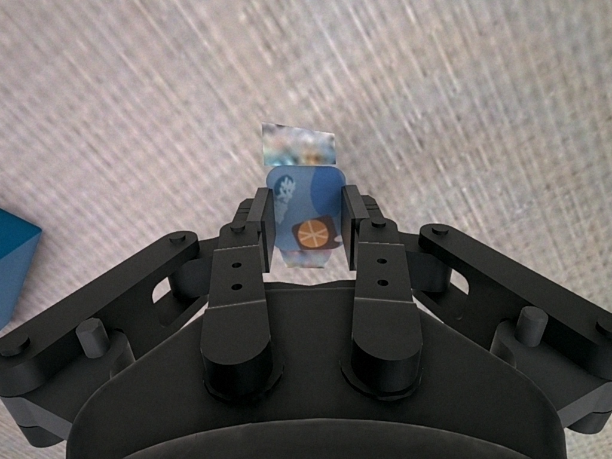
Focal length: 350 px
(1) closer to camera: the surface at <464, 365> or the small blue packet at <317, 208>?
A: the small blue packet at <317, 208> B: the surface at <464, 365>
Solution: B
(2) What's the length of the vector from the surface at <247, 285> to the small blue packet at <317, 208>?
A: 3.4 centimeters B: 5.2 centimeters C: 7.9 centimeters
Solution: C
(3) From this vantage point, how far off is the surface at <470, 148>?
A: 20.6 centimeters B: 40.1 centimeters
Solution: A
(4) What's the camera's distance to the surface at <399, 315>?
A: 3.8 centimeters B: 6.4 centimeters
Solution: B
